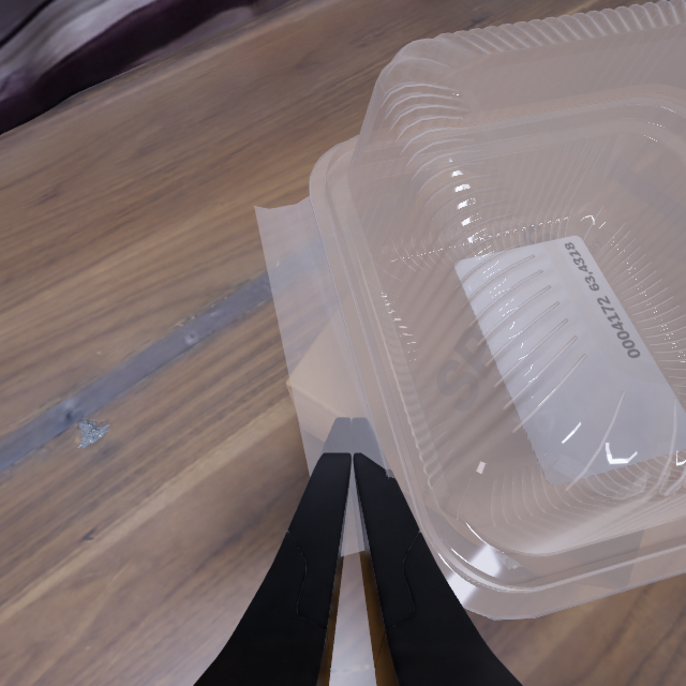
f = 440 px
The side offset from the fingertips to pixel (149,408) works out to 12.1 cm left.
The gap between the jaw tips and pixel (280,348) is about 17.4 cm.
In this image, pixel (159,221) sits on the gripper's left.
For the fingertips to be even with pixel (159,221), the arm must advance 23.1 cm.
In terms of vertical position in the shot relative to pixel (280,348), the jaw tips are further down.
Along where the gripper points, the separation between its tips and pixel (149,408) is 9.4 cm.
